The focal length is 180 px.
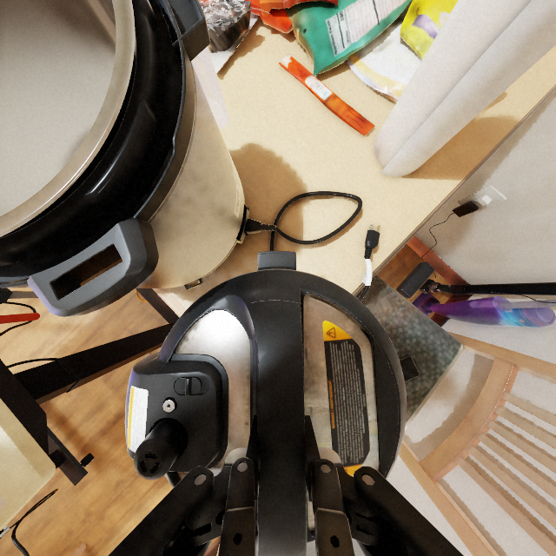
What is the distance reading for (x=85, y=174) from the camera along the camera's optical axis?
0.107 metres

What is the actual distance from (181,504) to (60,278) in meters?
0.145

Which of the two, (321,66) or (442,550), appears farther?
(321,66)

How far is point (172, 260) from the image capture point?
18.9cm

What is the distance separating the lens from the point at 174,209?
14.3 centimetres

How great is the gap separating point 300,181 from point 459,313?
3.285 feet

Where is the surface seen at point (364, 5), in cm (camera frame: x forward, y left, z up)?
(30.8, -15.0, 47.1)

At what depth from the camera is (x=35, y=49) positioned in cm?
17.7

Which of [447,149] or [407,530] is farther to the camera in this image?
[447,149]

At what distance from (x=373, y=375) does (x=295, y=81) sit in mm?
522

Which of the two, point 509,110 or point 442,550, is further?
point 509,110

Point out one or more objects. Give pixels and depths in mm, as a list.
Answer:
- white paper roll [493,36]: 161 mm
- wooden chair [403,320]: 599 mm
- steam valve [151,461]: 125 mm
- vacuum cleaner [524,288]: 659 mm
- black power cord [354,198]: 323 mm

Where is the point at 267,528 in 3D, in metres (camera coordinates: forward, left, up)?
(0.108, 0.007, -0.152)

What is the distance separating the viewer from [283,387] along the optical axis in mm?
116

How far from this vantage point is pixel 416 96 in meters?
0.234

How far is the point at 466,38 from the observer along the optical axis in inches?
6.84

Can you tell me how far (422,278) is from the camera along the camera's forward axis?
1024mm

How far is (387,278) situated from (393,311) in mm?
566
